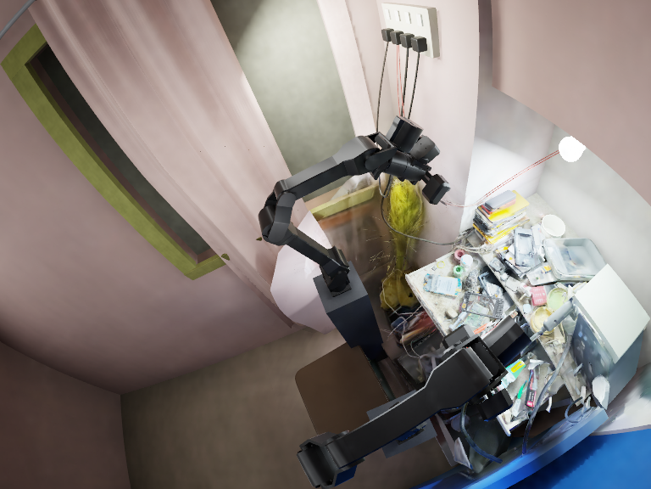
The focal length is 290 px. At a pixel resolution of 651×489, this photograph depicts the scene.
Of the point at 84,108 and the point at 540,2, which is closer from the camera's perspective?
the point at 540,2

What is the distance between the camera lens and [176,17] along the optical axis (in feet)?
1.462

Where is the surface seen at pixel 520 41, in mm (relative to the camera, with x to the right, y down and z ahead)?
(339, -354, 335)

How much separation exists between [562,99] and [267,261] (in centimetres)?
109.8

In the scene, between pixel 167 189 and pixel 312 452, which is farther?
pixel 167 189

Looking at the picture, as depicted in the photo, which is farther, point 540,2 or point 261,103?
point 261,103

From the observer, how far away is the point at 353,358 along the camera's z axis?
115.1 cm

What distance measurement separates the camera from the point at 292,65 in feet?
2.400

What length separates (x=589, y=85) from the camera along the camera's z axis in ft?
0.835

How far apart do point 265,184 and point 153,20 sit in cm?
60.3

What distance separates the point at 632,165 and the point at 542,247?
0.521 metres

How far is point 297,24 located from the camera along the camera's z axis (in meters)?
0.640

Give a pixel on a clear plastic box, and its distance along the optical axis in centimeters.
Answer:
(560, 256), 66.2 centimeters

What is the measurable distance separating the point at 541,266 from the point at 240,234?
0.996m

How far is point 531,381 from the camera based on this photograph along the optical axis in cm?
55.1

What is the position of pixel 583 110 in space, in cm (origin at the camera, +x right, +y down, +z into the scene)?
(40.6, -21.0, 29.1)

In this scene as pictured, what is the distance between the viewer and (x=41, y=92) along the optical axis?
1.357ft

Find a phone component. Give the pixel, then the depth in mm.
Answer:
[432, 282], 815 mm

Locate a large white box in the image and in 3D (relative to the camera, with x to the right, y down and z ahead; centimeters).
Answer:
(616, 309), at (67.6, 15.0, 41.5)

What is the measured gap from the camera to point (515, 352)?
0.331m
